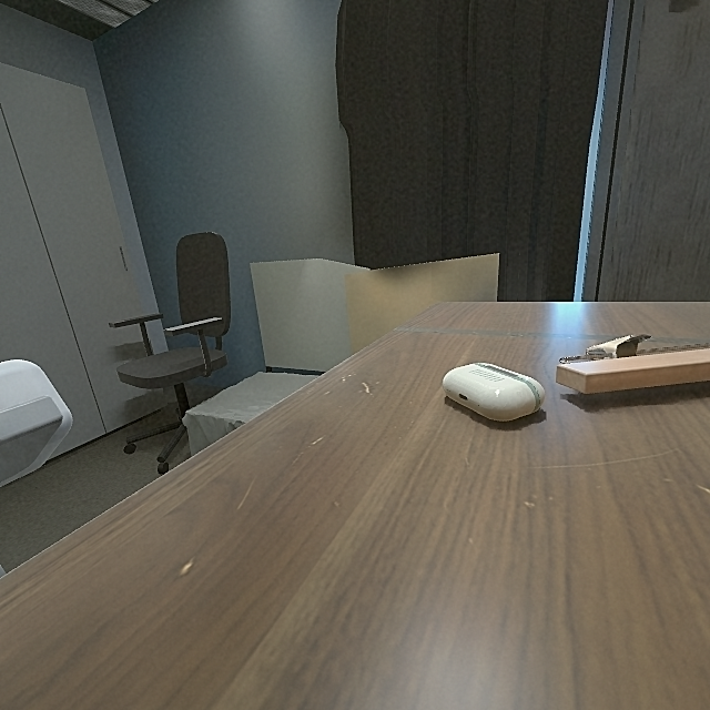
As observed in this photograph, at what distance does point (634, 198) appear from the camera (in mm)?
1361

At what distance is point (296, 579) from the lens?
12.1cm

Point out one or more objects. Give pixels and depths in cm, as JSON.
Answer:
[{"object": "white case", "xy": [465, 388], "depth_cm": 22.3}]

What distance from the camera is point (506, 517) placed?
0.140 m

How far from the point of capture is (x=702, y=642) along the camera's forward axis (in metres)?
0.094

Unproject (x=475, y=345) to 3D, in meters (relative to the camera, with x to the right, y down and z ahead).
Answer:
(0.126, -0.010, 0.366)

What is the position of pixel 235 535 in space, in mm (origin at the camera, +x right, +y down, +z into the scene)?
(-49, 73, 143)

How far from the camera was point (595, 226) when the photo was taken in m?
1.426

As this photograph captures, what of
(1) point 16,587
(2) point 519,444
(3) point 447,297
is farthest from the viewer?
(3) point 447,297

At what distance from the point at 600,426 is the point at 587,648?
0.442 ft

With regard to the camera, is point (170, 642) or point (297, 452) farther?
point (297, 452)

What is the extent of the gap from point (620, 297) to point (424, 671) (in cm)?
179.3

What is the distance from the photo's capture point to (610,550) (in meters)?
0.122

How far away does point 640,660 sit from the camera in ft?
0.298

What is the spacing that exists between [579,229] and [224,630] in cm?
172.7

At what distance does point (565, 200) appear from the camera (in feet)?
4.642

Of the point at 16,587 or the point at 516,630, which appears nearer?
the point at 516,630

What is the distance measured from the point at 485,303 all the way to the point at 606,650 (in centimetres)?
54.6
